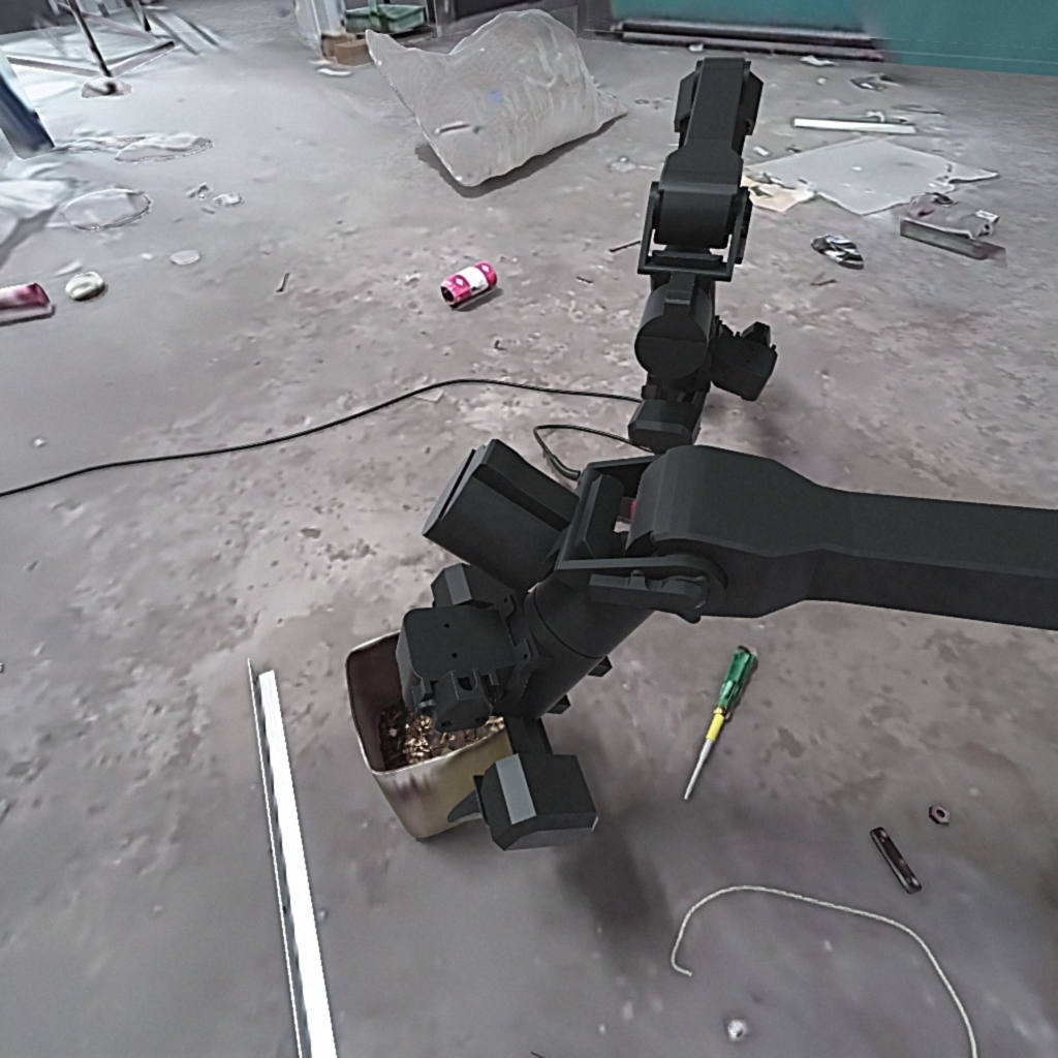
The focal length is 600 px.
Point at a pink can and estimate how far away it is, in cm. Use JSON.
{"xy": [483, 281], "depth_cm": 115.2}
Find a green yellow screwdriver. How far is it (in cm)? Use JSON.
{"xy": [736, 675], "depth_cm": 59.6}
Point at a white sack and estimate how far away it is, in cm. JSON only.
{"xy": [490, 124], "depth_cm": 152.4}
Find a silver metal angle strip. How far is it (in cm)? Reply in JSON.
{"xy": [285, 823], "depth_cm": 53.3}
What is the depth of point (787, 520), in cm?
25.1
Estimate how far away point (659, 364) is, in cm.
48.8
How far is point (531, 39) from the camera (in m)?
1.67
